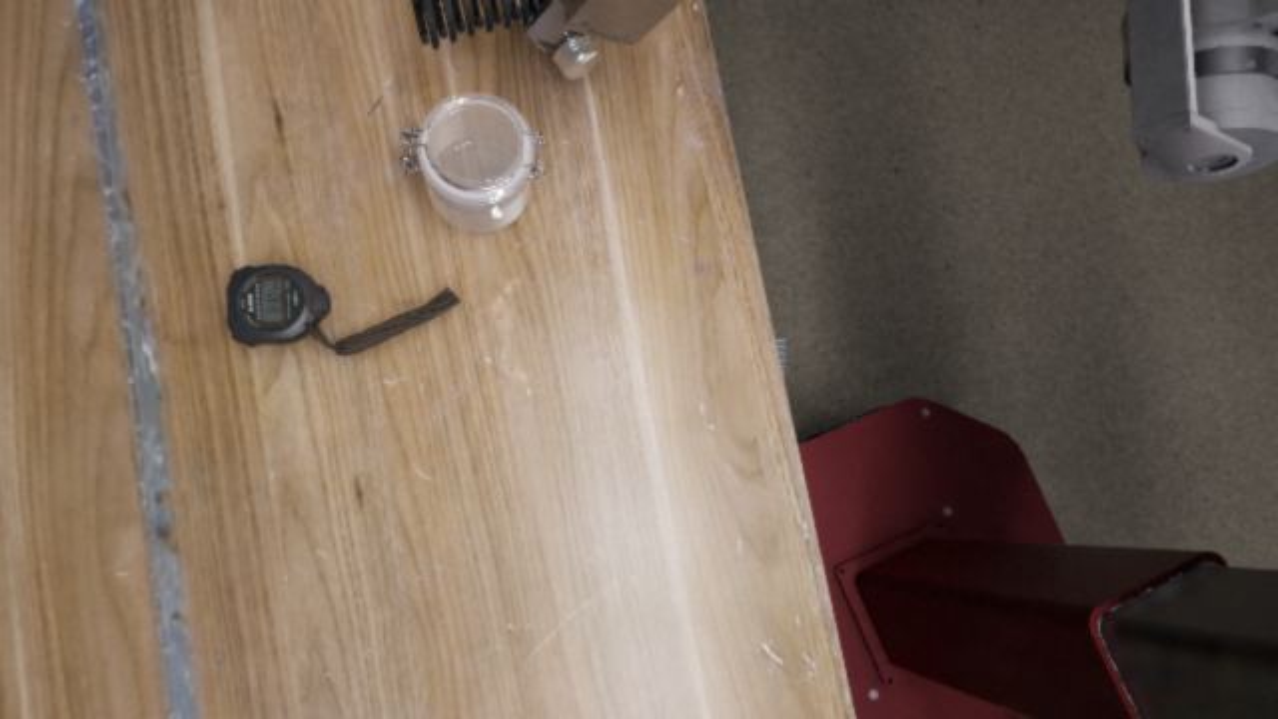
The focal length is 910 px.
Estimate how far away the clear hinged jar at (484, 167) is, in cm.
68.4
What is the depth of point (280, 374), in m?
0.671
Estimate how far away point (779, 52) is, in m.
1.738
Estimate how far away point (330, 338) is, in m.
0.680
